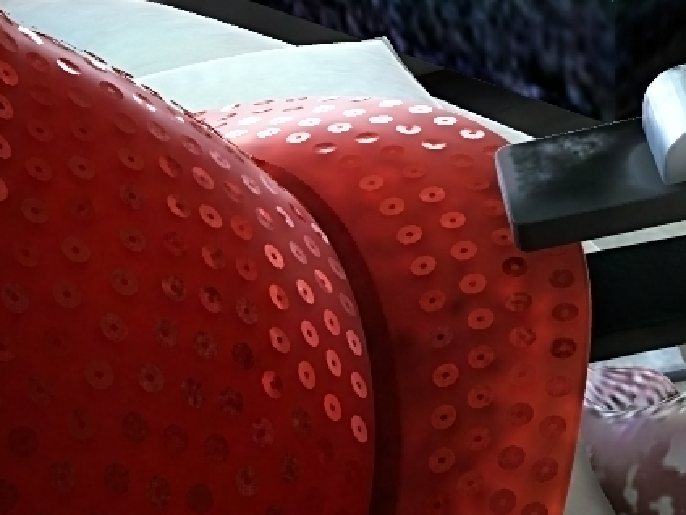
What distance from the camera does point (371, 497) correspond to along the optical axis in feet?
1.134

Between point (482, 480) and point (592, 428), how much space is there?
0.172 m

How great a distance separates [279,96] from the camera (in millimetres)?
1328

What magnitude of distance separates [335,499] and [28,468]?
0.059m

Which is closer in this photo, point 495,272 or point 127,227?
point 127,227

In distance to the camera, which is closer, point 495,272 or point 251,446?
point 251,446

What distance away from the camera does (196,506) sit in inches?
12.30

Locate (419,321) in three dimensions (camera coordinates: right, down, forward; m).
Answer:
(0.014, 0.011, 0.363)

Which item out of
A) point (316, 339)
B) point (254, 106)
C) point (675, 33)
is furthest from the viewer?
point (675, 33)

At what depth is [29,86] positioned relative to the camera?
335 mm

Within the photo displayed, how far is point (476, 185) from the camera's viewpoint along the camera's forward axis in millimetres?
386

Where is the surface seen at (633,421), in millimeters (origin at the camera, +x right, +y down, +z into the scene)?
(70, 40, 494)

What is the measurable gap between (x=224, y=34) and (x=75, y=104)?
1326mm

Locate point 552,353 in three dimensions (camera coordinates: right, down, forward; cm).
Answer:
(3.6, 1.6, 35.0)

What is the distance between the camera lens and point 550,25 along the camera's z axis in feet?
5.815

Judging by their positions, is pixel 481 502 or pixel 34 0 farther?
pixel 34 0

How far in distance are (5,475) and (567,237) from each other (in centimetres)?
10.9

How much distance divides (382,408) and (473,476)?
0.025 metres

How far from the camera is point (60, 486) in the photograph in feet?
0.978

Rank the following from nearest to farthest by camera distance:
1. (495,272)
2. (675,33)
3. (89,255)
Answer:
(89,255) < (495,272) < (675,33)

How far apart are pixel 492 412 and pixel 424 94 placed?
41.56 inches

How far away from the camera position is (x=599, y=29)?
1.726 m

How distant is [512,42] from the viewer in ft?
5.974
